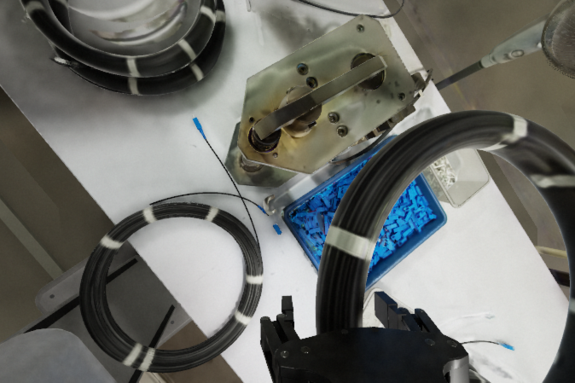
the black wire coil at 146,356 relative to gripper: 26.2 centimeters to the left; 19.8 centimeters down; 26.5 centimeters forward
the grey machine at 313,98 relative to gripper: 0.5 centimeters to the left; 17.8 centimeters up; 5.8 centimeters forward
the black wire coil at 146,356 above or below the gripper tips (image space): below
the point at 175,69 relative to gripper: 21.9 centimeters to the left; 29.8 centimeters up; 24.9 centimeters forward
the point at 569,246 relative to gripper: 24.4 centimeters to the right; 3.0 centimeters up; 4.0 centimeters forward
